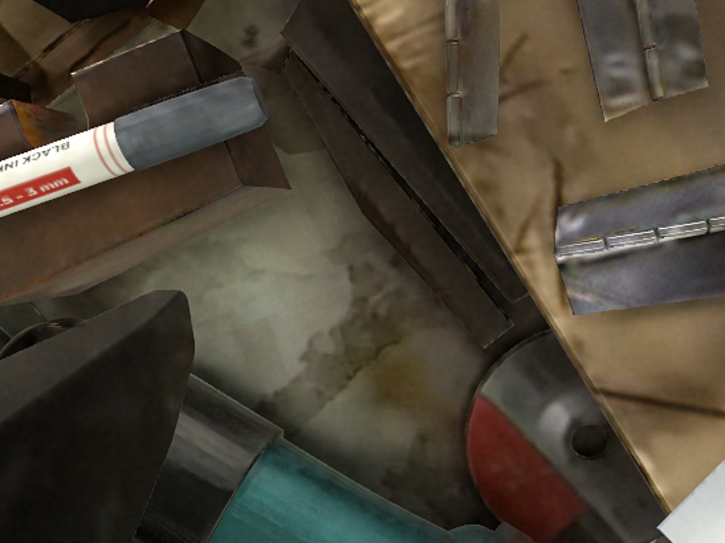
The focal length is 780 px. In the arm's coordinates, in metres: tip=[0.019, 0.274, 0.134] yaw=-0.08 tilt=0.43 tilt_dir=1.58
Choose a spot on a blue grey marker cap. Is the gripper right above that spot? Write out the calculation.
Blue grey marker cap: pixel (215, 99)
Where the gripper would land: (474, 279)
Gap right in the image ≈ -0.082 m
Gap up in the image ≈ 0.058 m
Image right, in the arm's axes = (cos(yaw), sin(yaw)) = (cos(-0.08), sin(-0.08)) = (0.997, -0.080)
Image up, in the arm's axes = (-sin(yaw), cos(yaw)) = (0.080, 0.997)
Move = gap right × image right + gap up × image up = -0.082 × (0.997, -0.080) + 0.058 × (0.080, 0.997) = (-0.077, 0.064) m
New position = tip + move = (0.019, 0.274) + (-0.077, 0.064) = (-0.058, 0.338) m
Distance to move = √((-0.077)² + 0.064²) = 0.100 m
Lined up (within 0.02 m)? 0.100 ≥ 0.02, so no
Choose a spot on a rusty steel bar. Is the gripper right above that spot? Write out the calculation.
Rusty steel bar: pixel (430, 249)
Where the gripper would land: (474, 279)
Gap right in the image ≈ -0.018 m
Gap up in the image ≈ 0.012 m
Image right, in the arm's axes = (cos(yaw), sin(yaw)) = (cos(-0.08), sin(-0.08)) = (0.997, -0.080)
Image up, in the arm's axes = (-sin(yaw), cos(yaw)) = (0.080, 0.997)
Move = gap right × image right + gap up × image up = -0.018 × (0.997, -0.080) + 0.012 × (0.080, 0.997) = (-0.017, 0.013) m
New position = tip + move = (0.019, 0.274) + (-0.017, 0.013) = (0.002, 0.287) m
Distance to move = √((-0.017)² + 0.013²) = 0.021 m
Lined up (within 0.02 m)? 0.021 ≥ 0.02, so no
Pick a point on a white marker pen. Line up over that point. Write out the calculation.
White marker pen: pixel (41, 180)
Where the gripper would land: (474, 279)
Gap right in the image ≈ -0.139 m
Gap up in the image ≈ 0.033 m
Image right, in the arm's axes = (cos(yaw), sin(yaw)) = (cos(-0.08), sin(-0.08)) = (0.997, -0.080)
Image up, in the arm's axes = (-sin(yaw), cos(yaw)) = (0.080, 0.997)
Move = gap right × image right + gap up × image up = -0.139 × (0.997, -0.080) + 0.033 × (0.080, 0.997) = (-0.136, 0.044) m
New position = tip + move = (0.019, 0.274) + (-0.136, 0.044) = (-0.117, 0.318) m
Distance to move = √((-0.136)² + 0.044²) = 0.143 m
Lined up before moving (within 0.02 m)? 0.143 ≥ 0.02, so no
